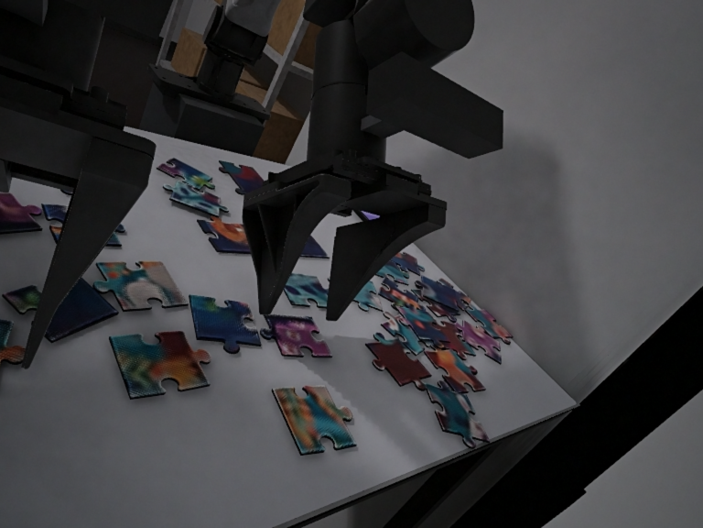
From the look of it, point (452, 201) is 63.4 centimeters from the camera.
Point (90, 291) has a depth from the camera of 28.7 centimeters.
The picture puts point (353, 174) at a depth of 29.2 centimeters.
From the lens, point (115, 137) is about 15.7 centimeters away.
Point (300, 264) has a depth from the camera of 45.6 centimeters.
